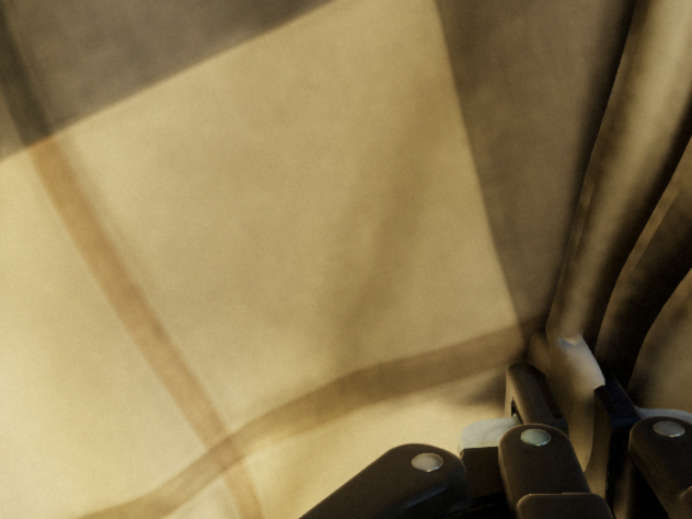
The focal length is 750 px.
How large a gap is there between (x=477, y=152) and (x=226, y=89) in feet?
0.16

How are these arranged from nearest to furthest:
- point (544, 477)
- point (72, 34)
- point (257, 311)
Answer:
point (544, 477)
point (72, 34)
point (257, 311)

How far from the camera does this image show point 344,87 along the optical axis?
0.477ft

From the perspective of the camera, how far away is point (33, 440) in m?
0.16

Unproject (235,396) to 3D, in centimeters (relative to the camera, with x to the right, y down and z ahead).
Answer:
(-2.4, 3.0, 16.7)

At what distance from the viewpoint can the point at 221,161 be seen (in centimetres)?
14.5

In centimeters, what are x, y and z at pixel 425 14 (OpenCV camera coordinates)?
(1.5, -4.5, 14.2)

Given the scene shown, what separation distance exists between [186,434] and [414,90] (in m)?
0.09

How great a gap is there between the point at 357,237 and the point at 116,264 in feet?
0.15

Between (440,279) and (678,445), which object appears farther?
(440,279)

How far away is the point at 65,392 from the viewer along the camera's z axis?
0.511ft

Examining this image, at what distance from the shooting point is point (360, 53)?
0.14m

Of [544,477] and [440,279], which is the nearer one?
[544,477]

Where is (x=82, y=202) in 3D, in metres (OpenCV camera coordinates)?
(-0.048, -0.010, 0.142)

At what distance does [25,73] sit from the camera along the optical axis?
0.14 m

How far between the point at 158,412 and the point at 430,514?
74 mm

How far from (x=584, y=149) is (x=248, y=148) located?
0.208 ft

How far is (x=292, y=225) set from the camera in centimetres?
15.3

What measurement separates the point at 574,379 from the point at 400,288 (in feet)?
0.13

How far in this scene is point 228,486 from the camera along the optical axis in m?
0.18

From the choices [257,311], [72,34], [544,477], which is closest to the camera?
[544,477]

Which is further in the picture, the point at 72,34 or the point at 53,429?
the point at 53,429

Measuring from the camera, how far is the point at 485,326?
150mm
